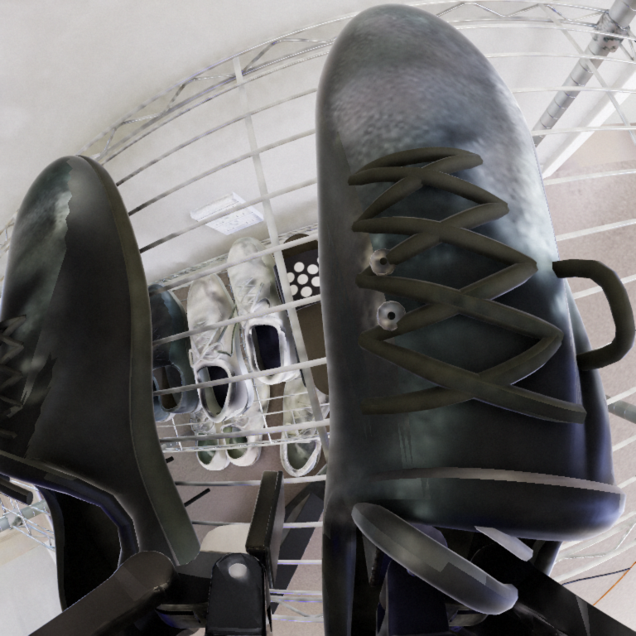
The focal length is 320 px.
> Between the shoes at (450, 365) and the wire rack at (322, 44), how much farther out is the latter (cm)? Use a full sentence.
The depth offset of the wire rack at (322, 44) relative to the shoes at (450, 365) is 12.5 cm.
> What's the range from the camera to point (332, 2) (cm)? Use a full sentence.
Measured from the camera, point (332, 2) is 16.8 cm away.
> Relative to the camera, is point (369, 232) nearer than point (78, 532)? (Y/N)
Y
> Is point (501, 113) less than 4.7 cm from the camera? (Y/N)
N
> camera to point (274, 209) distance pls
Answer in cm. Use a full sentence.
Point (274, 209) sits 55.8 cm from the camera.
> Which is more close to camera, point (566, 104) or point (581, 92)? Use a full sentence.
Measured from the camera, the closer of point (566, 104) and point (581, 92) is point (566, 104).
